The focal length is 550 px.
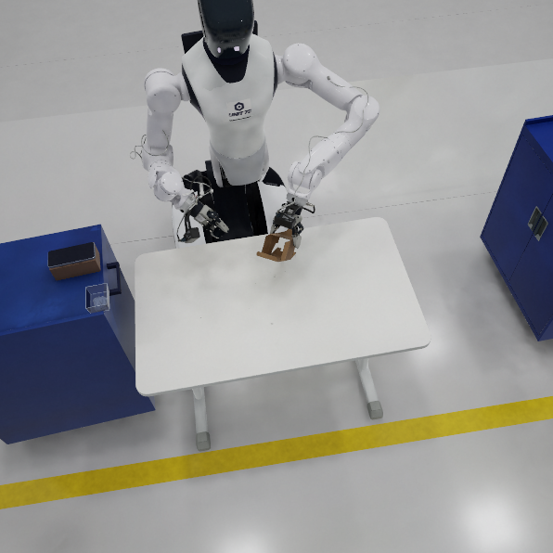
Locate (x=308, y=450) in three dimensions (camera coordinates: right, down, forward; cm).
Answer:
(13.7, 74.6, 234.6)

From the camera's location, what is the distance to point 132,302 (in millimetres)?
2358

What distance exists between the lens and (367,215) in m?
3.15

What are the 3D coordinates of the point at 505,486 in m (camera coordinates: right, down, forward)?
(0.931, 0.855, 2.223)

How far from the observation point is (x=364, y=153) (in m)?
3.47

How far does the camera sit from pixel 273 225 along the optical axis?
1.91m

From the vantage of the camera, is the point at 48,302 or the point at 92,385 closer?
the point at 48,302

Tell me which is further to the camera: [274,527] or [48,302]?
[274,527]

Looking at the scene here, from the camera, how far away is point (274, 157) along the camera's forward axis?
3484 mm

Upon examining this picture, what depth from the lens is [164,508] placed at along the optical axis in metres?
2.23

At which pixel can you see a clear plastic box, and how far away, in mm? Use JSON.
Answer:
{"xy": [91, 292], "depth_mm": 1825}

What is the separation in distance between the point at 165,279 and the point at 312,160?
27.63 inches

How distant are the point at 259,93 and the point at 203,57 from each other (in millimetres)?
213

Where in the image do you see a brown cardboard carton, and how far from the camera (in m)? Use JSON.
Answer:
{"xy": [282, 257], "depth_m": 1.855}

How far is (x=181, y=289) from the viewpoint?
2.01 meters

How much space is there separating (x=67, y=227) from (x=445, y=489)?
2430 mm

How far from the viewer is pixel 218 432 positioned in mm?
2410

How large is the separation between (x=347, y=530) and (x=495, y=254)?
4.953ft

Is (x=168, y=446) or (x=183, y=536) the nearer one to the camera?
(x=183, y=536)

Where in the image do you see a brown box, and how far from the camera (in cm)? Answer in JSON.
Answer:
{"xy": [57, 274], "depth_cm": 184.9}
